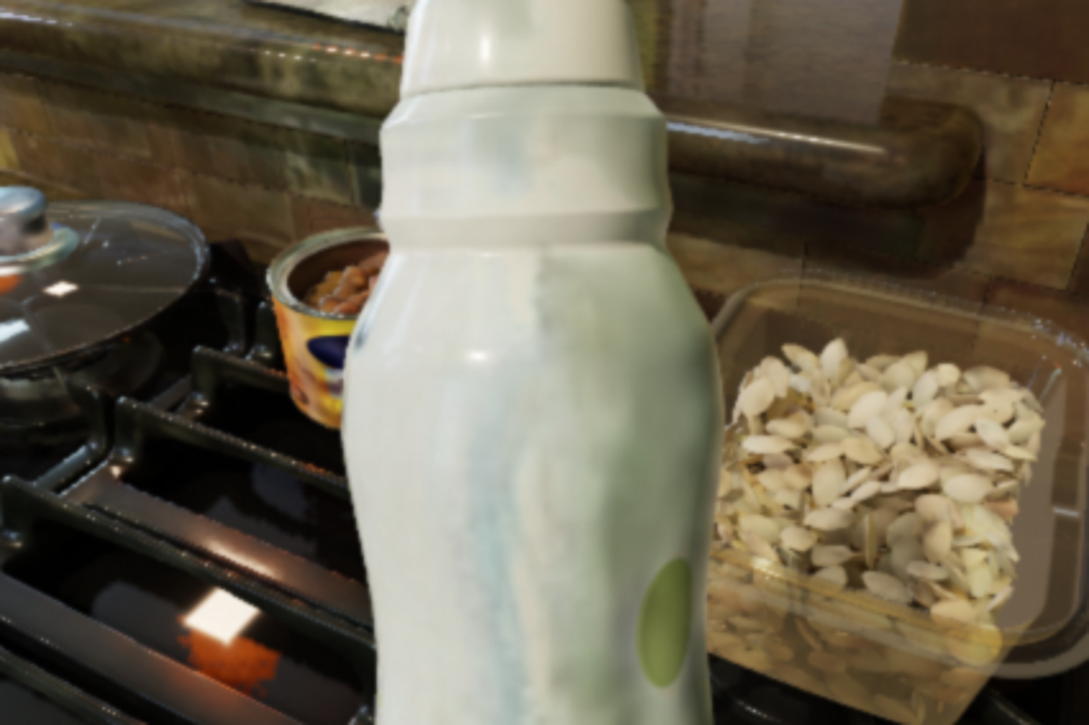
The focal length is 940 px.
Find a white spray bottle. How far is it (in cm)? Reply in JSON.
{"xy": [511, 439], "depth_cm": 10.7}
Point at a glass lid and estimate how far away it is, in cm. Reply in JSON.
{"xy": [21, 308], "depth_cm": 47.1}
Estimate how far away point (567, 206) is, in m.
0.108
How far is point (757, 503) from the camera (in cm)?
32.3
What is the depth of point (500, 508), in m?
0.109
